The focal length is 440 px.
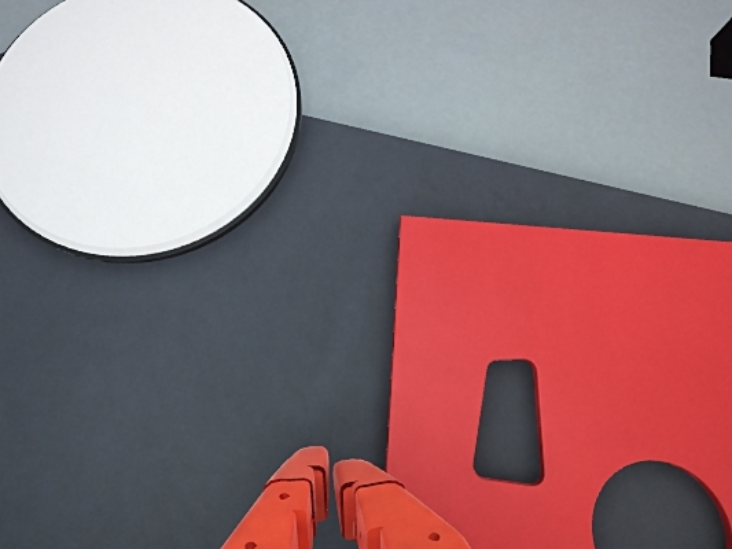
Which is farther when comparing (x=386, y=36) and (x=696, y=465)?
(x=386, y=36)

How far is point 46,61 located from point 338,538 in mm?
180

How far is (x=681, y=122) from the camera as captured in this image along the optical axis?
0.16 meters

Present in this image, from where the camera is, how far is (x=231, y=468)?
0.407 feet

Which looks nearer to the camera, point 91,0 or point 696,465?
point 696,465

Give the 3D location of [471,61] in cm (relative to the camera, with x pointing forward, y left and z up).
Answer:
(16.4, -3.9, 7.9)

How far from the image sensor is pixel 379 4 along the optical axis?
168 millimetres

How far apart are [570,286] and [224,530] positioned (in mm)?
124

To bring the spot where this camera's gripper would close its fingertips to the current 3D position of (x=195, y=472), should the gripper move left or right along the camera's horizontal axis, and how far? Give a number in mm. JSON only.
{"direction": "left", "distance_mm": 54}

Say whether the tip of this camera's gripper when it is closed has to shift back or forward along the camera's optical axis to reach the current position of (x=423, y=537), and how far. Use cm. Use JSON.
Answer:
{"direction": "back", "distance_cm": 2.5}

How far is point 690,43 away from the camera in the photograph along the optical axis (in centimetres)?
17.0

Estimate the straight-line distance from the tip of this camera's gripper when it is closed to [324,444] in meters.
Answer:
0.04

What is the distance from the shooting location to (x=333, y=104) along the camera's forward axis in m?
0.16

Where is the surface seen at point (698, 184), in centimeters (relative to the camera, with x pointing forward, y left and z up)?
(15.6, -11.4, 3.1)

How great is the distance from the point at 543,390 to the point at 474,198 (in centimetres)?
6.3

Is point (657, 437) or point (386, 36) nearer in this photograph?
point (657, 437)

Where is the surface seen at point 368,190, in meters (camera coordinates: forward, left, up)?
(0.146, -0.001, 0.028)

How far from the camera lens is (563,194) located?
15.0 centimetres

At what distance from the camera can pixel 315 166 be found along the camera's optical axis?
14.8 centimetres

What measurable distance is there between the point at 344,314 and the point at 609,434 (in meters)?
0.08

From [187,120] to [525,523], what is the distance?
0.16 meters

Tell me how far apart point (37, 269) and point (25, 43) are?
0.08 m

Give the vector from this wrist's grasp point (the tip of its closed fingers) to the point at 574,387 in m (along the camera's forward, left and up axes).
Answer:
(0.043, -0.055, 0.004)

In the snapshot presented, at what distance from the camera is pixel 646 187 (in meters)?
0.15

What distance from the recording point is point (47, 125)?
0.14 metres
